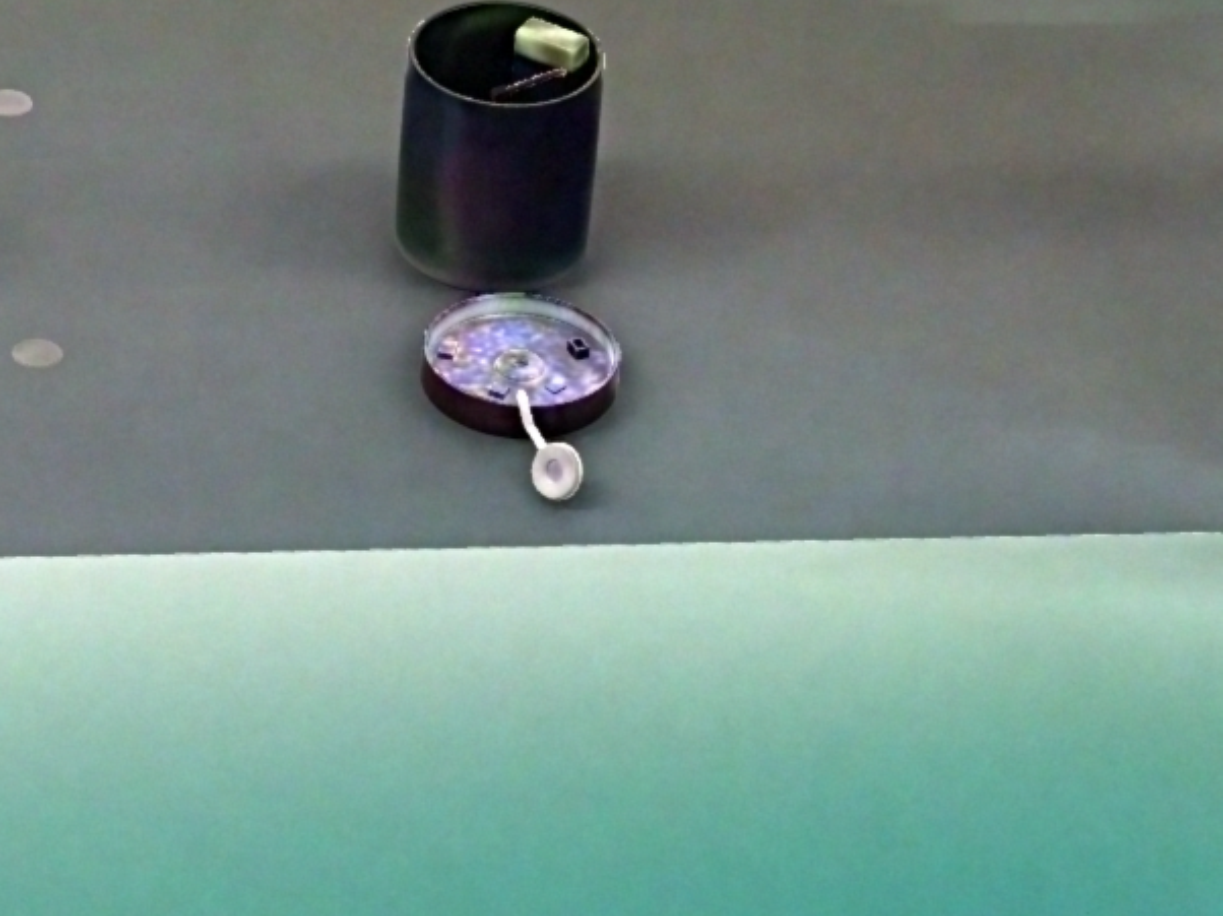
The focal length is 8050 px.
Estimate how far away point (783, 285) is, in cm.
253.0
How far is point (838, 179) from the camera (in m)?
2.58
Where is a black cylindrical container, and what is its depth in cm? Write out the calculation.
Location: (476, 135)
Edge pixels: (400, 139), (596, 155)
Size in the image = √((596 - 400)² + (155 - 139)²) = 197 px
Actual size ≈ 6.1 cm
Depth = focal length · actual size / size in the image = 8050 · 6.1 / 197 = 249.3 cm
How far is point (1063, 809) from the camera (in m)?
2.31
